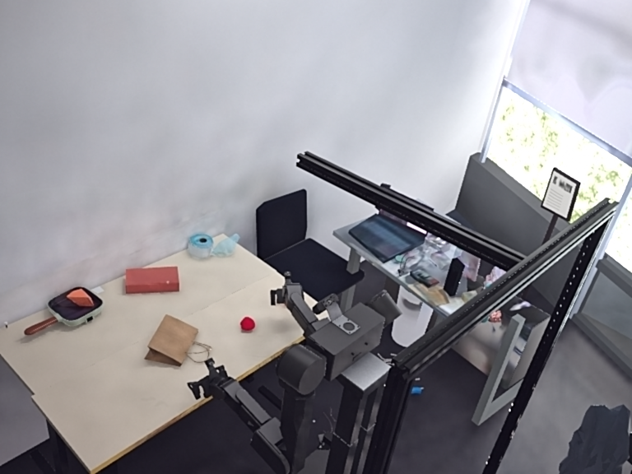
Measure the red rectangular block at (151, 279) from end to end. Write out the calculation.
Actual size ≈ 22.9 cm
Endpoints: (125, 281), (178, 278)
Apparent size = √((178 - 125)² + (281 - 278)²) = 53 px
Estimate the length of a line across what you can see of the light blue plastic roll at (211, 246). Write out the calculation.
Actual size ≈ 23.1 cm
Endpoints: (188, 246), (236, 246)
Apparent size = 236 - 188 = 48 px
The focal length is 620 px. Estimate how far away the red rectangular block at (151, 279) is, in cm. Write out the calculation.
Depth = focal length · actual size / apparent size = 620 · 22.9 / 53 = 267.9 cm
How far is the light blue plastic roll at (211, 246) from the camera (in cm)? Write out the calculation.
Depth = focal length · actual size / apparent size = 620 · 23.1 / 48 = 298.4 cm
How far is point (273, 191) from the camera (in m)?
3.364
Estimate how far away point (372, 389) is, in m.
1.969
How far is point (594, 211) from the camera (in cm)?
168.7
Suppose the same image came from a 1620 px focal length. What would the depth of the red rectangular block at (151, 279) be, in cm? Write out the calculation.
Depth = focal length · actual size / apparent size = 1620 · 22.9 / 53 = 700.0 cm
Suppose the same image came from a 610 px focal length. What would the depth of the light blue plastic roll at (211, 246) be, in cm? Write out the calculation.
Depth = focal length · actual size / apparent size = 610 · 23.1 / 48 = 293.6 cm
